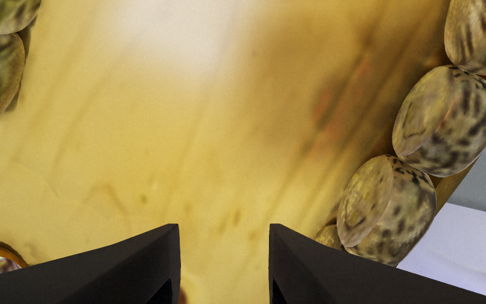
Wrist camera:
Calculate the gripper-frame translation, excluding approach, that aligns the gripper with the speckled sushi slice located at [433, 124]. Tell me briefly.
75 mm right and 10 mm up, then it's aligned.

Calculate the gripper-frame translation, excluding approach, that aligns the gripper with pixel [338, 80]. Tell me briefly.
46 mm right and 19 mm up, then it's aligned.

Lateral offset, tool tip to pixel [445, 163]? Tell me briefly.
Should be 80 mm right.

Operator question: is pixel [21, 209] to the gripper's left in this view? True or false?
True.

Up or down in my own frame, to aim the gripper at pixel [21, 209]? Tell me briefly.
It's down.

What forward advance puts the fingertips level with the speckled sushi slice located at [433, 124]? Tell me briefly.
Still 70 mm.

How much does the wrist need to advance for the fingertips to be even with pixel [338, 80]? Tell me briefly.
107 mm more.

